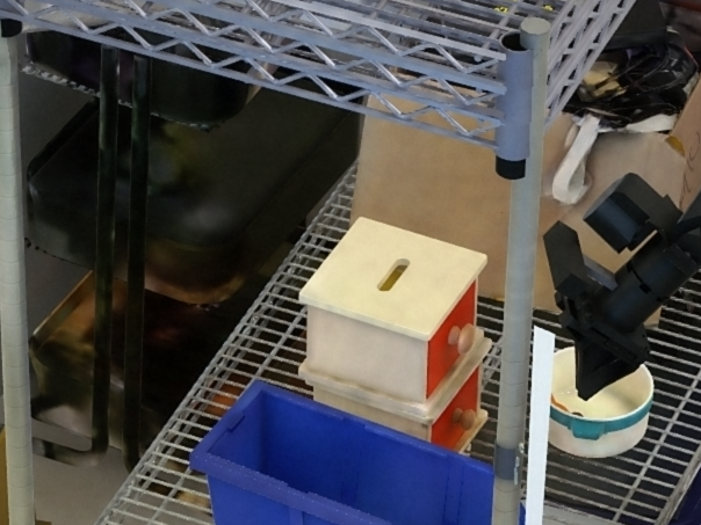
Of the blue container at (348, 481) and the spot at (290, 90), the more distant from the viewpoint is the blue container at (348, 481).
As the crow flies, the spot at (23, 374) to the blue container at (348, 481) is 0.49 m.
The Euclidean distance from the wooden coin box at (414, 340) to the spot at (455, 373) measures 0.11 m.
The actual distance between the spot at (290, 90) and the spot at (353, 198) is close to 1.07 m.
